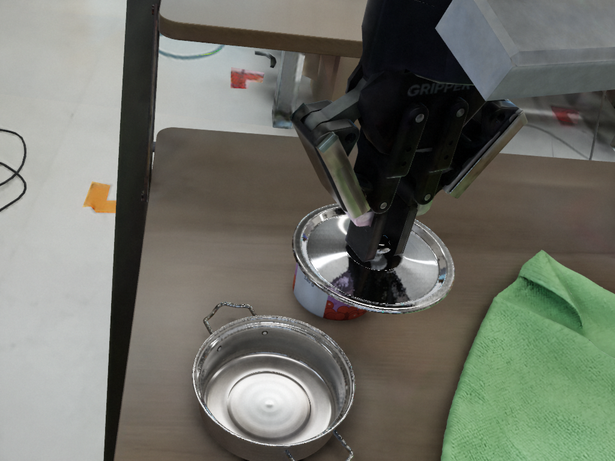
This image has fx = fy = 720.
The silver pot @ (295, 370) is how far from the camera? Report lengths in m.
=> In camera coordinates, the silver pot @ (295, 370) has a depth of 0.480 m.
The spot at pixel (487, 38) is how far from the camera? Report lengths in m.
=> In camera coordinates, the spot at pixel (487, 38) has a depth of 0.235 m.
The spot at pixel (397, 316) is how far from the camera? Report lengths in m.
=> In camera coordinates, the spot at pixel (397, 316) has a depth of 0.535 m.
The spot at pixel (521, 244) is how far from the camera? Report lengths in m.
=> In camera coordinates, the spot at pixel (521, 244) has a depth of 0.627 m.
The spot at pixel (69, 362) is how far from the camera? Report lengths in m.
=> In camera coordinates, the spot at pixel (69, 362) has a depth of 1.315 m.
The spot at pixel (323, 268) is how far from the camera? Report lengths in m.
=> In camera coordinates, the spot at pixel (323, 268) has a depth of 0.410 m.
